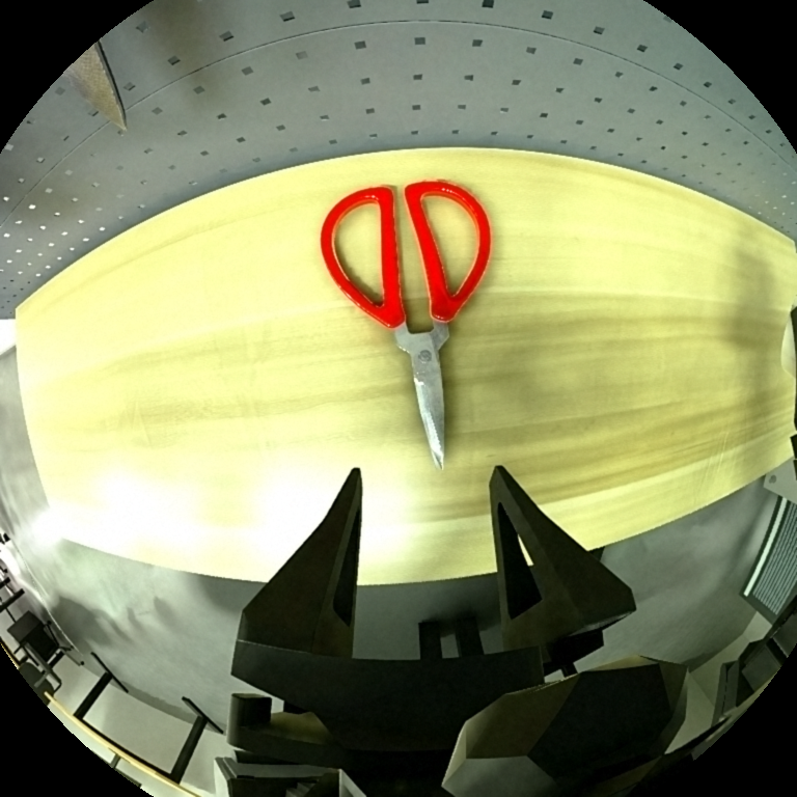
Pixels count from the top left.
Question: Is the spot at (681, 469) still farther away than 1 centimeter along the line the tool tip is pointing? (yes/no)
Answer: yes

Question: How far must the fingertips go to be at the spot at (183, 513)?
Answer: The spot at (183, 513) is 19.6 centimeters away.

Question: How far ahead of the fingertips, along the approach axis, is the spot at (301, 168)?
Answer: 13.1 centimeters ahead.

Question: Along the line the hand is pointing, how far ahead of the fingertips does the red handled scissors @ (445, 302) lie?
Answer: Around 7.6 centimeters forward.

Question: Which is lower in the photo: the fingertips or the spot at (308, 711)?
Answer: The spot at (308, 711) is lower in the photo.

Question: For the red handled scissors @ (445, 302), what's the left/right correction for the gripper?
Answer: Best guess: 1.2 centimeters right.

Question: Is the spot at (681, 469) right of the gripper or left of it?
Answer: Right, judging by the image.

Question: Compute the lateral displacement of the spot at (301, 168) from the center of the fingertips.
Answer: Something like 7.1 centimeters left.

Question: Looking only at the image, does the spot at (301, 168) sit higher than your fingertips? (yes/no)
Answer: Yes.

